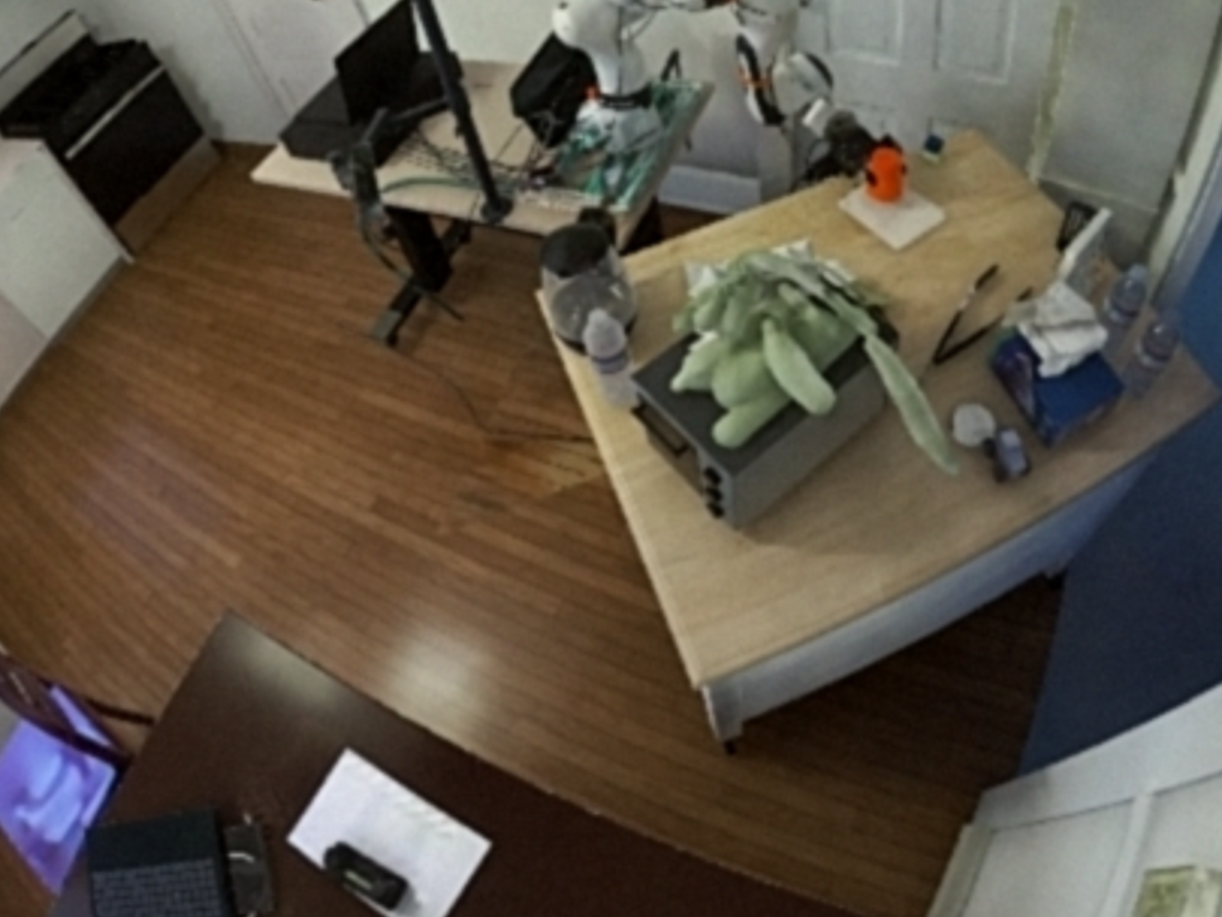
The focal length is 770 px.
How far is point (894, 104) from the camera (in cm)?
205.1
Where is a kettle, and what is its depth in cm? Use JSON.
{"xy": [583, 269], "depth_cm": 116.4}
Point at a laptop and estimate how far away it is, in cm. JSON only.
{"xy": [134, 900], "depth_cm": 100.0}
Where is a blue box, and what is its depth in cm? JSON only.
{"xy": [1048, 411], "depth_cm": 97.1}
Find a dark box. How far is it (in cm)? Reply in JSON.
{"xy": [770, 450], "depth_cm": 93.7}
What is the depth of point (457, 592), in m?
2.105
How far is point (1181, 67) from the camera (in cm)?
102.8
